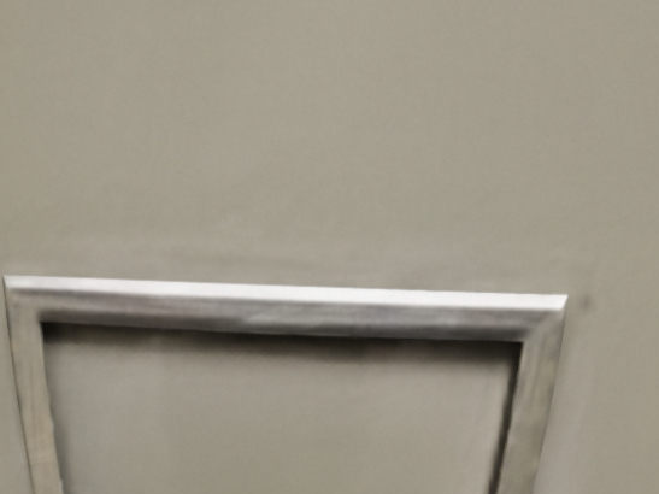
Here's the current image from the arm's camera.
(1) Is point (411, 458) nearer than 200 millimetres to the camera or not? Write 1 for yes and 0 for no.
Solution: 1
(2) depth from camera for point (64, 335)
Solution: 95 millimetres.
(3) Determine the distance from point (64, 335) to point (411, 458).
Solution: 59 millimetres.
(4) What's the camera depth reading for point (451, 490)?
Solution: 101 millimetres.
(5) Give me the depth of point (271, 300).
Solution: 91 millimetres.
